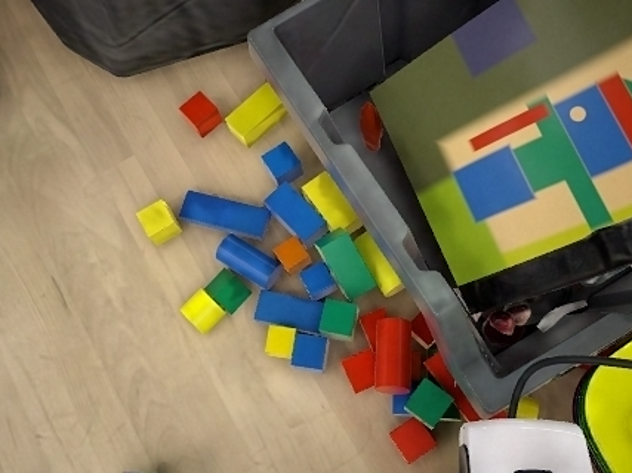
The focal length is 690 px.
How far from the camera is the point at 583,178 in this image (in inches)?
18.22

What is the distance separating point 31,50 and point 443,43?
19.48 inches

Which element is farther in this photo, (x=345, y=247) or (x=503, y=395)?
(x=345, y=247)

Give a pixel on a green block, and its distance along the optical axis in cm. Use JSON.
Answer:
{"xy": [236, 291], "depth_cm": 65.7}

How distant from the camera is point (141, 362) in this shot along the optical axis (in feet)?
2.15

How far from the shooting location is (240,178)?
70.5cm

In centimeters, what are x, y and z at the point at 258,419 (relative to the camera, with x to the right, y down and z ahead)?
(-5.3, 16.8, 63.0)

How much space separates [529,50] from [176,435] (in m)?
0.44

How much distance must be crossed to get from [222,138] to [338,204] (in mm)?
155

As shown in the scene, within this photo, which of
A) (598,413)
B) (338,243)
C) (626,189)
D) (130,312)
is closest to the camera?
(626,189)

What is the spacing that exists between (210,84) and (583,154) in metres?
0.42

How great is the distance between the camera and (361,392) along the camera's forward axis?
629 millimetres

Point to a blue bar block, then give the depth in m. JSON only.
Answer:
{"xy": [304, 219], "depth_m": 0.653}

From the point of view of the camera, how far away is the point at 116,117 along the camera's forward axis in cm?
74.0

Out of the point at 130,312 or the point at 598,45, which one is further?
the point at 130,312

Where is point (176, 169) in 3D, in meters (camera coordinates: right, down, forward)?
(-0.146, -0.071, 0.715)

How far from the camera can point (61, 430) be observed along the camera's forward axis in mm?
643

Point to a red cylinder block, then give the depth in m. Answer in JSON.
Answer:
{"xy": [388, 355], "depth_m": 0.580}

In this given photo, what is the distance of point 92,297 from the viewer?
68.0cm

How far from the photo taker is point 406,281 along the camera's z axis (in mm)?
494

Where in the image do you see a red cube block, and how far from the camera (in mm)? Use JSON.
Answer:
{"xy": [421, 441], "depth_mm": 583}
